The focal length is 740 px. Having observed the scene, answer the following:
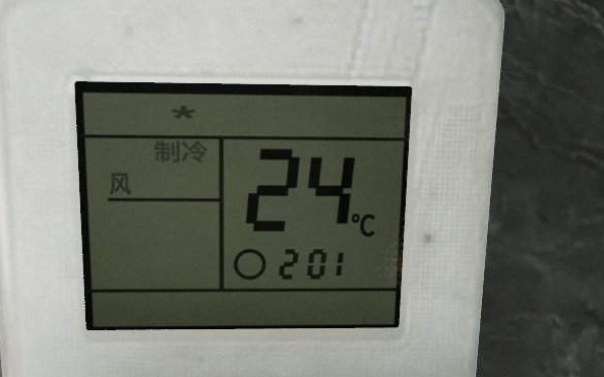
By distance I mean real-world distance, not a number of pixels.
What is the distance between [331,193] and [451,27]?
0.021 meters

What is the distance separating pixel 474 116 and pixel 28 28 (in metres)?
0.045

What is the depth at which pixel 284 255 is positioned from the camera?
0.256ft

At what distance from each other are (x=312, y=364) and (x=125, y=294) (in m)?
0.022

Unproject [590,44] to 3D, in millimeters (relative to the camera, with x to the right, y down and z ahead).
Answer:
(70, -35, 180)

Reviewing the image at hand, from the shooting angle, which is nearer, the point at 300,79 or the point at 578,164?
the point at 300,79

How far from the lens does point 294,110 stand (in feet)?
0.246

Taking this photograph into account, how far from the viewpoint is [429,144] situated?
0.077 meters

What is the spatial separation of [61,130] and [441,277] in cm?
4.2

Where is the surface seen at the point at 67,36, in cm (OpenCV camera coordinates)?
(-2.3, -1.5, 7.2)

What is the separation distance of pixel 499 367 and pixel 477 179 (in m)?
0.113

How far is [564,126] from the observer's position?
0.180m

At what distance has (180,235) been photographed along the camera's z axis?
0.077m

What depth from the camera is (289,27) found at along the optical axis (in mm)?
73

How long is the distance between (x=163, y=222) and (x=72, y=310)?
14mm

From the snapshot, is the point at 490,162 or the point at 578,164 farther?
the point at 578,164

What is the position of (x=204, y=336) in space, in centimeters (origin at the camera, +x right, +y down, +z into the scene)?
(-1.0, 1.6, 7.9)

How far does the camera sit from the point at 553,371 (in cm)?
18.0

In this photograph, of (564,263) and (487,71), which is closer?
(487,71)

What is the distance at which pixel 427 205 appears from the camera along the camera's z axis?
0.257ft

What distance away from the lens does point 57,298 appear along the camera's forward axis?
77 millimetres
